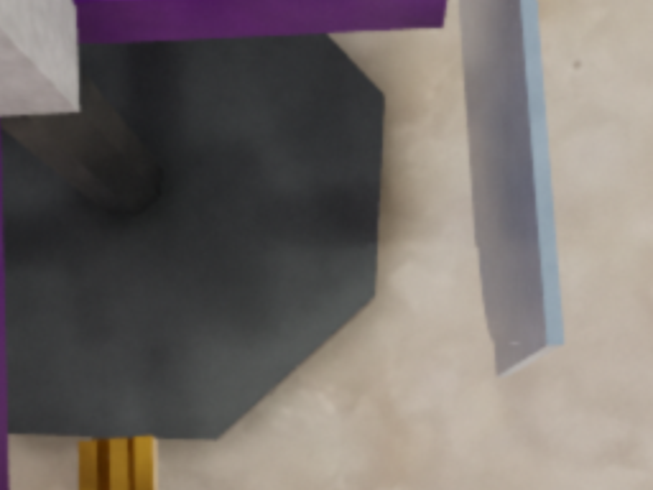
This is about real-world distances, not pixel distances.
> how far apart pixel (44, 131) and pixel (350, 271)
124 millimeters
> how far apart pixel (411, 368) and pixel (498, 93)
152 millimeters
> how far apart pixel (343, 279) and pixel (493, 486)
83 millimeters
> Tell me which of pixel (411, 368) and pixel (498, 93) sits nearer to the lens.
pixel (498, 93)
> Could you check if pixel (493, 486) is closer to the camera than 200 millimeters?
no
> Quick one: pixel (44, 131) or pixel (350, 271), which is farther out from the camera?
pixel (350, 271)
